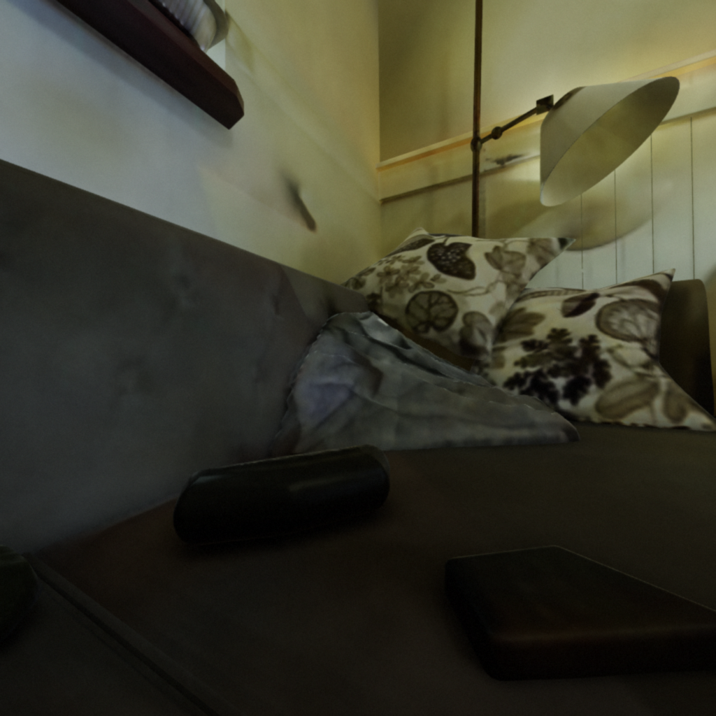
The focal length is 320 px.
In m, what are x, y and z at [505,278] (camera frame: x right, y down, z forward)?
(0.340, -0.183, 0.733)

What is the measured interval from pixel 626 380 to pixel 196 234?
68.7 cm

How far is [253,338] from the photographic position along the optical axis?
0.449 meters

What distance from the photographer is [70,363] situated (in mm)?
263

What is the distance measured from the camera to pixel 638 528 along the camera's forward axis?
20.2 cm

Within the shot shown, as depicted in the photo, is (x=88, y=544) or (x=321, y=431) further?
(x=321, y=431)

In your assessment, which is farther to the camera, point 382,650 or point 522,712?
point 382,650

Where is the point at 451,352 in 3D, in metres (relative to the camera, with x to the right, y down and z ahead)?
(0.256, -0.014, 0.873)

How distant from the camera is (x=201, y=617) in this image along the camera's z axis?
14.1 cm

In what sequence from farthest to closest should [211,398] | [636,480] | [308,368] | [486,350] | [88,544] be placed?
1. [486,350]
2. [308,368]
3. [211,398]
4. [636,480]
5. [88,544]

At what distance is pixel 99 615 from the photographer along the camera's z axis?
147mm

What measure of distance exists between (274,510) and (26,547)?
0.162 metres

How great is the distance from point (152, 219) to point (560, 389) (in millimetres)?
656

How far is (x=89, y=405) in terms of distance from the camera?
0.262m

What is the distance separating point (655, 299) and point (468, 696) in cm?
75.8

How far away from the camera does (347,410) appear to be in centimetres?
42.1

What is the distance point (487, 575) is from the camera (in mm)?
138
